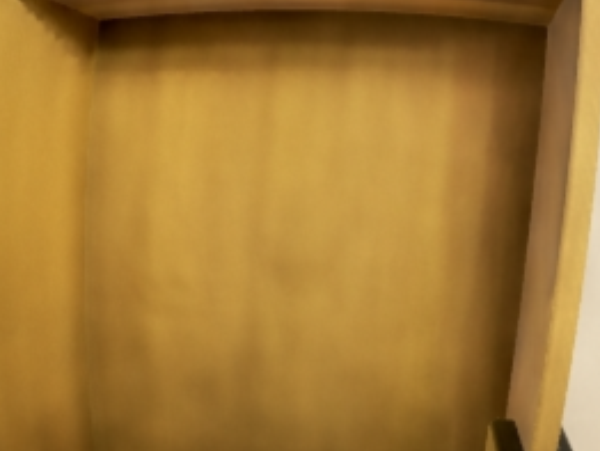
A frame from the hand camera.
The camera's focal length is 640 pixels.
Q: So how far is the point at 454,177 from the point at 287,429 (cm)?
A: 9.4
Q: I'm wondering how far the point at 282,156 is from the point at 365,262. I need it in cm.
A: 4.0
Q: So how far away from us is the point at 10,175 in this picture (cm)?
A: 16.8
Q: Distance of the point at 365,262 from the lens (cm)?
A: 18.7
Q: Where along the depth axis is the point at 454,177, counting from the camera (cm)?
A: 18.0
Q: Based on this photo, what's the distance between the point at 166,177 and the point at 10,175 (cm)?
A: 5.1
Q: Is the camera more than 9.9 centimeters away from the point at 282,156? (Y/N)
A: Y
